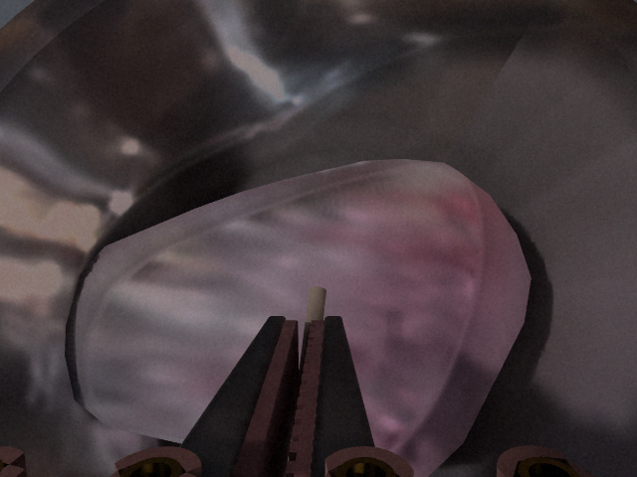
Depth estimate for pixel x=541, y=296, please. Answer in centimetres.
roughly 20.0 centimeters
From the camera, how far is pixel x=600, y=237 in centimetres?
roughly 17.1 centimeters
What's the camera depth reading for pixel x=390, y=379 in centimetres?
roughly 15.5 centimeters
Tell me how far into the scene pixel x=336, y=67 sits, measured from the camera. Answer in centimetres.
roughly 20.7 centimeters
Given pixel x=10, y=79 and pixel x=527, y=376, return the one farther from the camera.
pixel x=527, y=376
